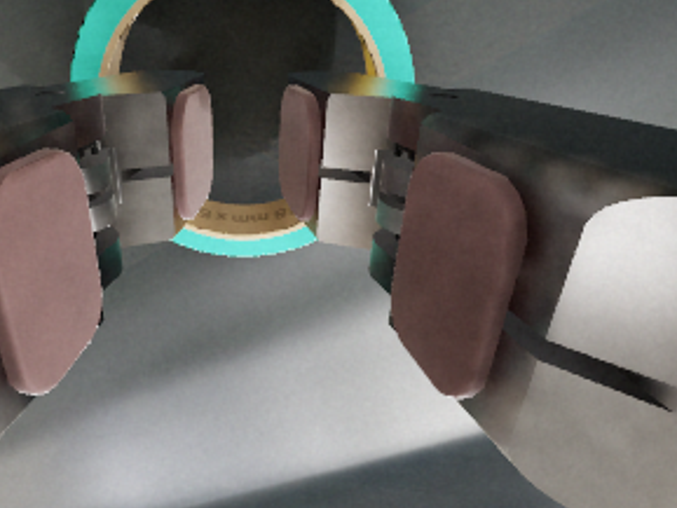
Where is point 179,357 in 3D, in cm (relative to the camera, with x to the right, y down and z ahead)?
(-8.3, 5.3, 23.7)

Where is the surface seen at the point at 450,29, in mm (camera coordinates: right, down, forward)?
(33, -70, 160)

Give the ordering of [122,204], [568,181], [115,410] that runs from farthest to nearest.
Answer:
[115,410], [122,204], [568,181]

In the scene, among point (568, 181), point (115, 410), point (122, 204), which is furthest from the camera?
point (115, 410)

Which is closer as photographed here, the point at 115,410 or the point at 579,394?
the point at 579,394

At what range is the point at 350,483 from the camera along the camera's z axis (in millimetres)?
333

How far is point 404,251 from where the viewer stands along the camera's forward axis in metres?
0.074

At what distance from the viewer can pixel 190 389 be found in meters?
0.254

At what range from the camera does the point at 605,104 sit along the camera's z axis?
0.186m

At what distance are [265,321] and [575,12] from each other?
16.3cm

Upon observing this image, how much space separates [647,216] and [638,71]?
0.163 m

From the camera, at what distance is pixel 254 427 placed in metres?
0.284

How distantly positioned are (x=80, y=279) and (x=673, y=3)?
0.619 ft

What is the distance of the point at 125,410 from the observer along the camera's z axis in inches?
10.19

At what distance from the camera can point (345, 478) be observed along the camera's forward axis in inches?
13.03

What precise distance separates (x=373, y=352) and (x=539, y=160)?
0.683 feet

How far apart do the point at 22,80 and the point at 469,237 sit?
0.511 ft

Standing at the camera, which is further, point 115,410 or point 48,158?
point 115,410

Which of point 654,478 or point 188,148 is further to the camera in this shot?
point 188,148

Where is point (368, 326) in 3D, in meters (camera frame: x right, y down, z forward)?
(0.013, 0.036, 0.241)

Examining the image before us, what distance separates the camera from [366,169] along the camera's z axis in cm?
10.4

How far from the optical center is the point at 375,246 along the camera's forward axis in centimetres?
10.0
